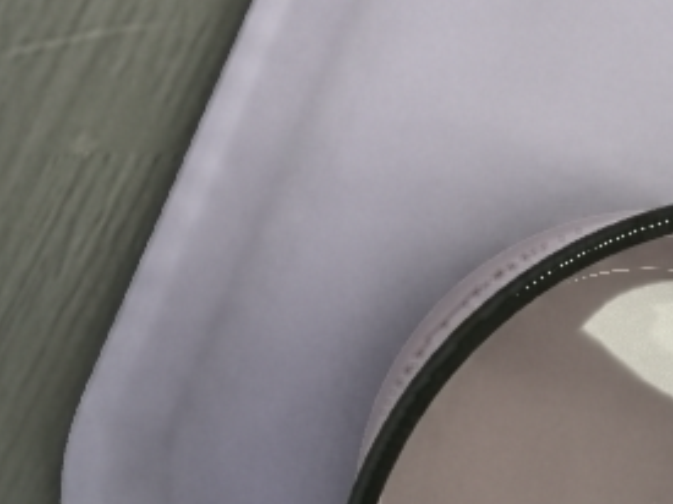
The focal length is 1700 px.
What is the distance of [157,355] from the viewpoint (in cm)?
23.8

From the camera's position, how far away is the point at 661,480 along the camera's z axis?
0.237 meters

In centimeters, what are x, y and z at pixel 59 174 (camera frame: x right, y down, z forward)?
(-3.9, -1.1, 24.7)

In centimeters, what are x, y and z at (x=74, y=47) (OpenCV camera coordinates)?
(-3.7, -2.9, 24.7)

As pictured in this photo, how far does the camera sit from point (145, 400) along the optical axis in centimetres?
23.9

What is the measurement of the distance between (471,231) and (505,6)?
0.033 m

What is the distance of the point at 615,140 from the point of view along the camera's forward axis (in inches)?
9.54

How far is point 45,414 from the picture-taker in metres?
0.248

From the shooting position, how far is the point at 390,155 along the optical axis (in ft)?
0.797

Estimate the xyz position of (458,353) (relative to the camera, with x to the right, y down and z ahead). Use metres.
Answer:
(0.011, 0.009, 0.159)

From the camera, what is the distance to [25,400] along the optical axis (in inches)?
9.77

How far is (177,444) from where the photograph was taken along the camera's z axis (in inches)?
9.61

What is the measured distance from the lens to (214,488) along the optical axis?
9.65 inches
